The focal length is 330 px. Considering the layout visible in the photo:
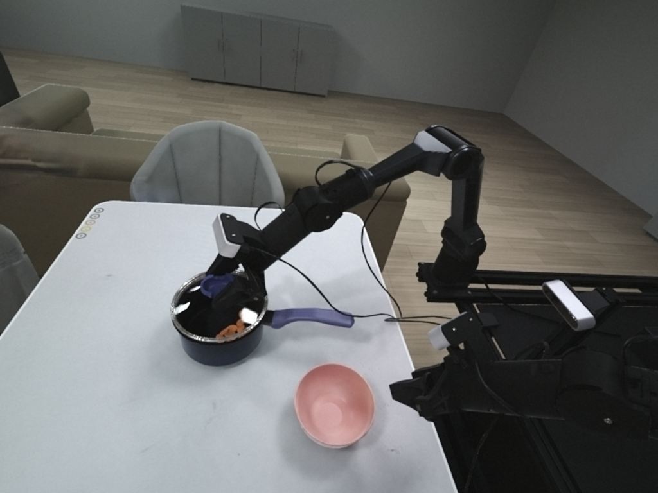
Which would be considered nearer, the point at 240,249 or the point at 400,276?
the point at 240,249

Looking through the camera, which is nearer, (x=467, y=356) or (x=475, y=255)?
(x=467, y=356)

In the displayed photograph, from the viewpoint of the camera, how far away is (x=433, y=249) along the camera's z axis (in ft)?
7.333

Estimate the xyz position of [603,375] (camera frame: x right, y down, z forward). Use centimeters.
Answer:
(24.9, 11.7, 29.6)

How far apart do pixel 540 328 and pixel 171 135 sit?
1.182 meters

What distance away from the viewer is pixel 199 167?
109.2cm

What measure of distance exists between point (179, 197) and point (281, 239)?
2.387 ft

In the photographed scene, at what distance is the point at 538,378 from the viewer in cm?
33.1

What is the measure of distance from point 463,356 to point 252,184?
0.895 metres

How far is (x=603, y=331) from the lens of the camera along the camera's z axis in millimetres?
849

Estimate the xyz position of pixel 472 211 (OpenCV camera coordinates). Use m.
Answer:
(0.303, -0.074, 0.687)

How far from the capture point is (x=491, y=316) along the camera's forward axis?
2.687ft

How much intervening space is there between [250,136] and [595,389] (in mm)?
1028

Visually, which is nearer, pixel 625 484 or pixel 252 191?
pixel 625 484

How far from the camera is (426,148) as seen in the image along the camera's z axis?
1.744ft

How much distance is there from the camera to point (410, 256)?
2.139m

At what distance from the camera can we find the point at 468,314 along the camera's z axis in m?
0.421
